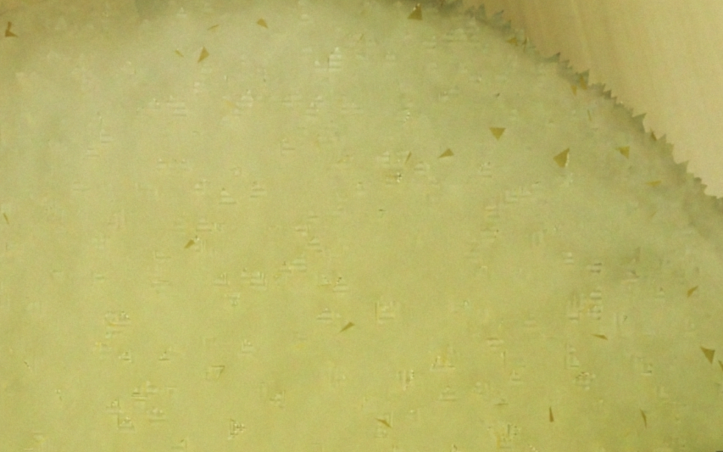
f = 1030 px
Judging by eye, the spot at (x=204, y=196) is 12cm from the camera.
Of the pair the spot at (x=599, y=122) and the spot at (x=308, y=404), the one farther out is the spot at (x=599, y=122).
The estimated distance from the spot at (x=392, y=21) to the spot at (x=163, y=340) is 6cm.
In camera coordinates, the spot at (x=163, y=340) has a depth of 11cm.
Relative to the camera, the spot at (x=423, y=198) sits at a depth of 13cm.
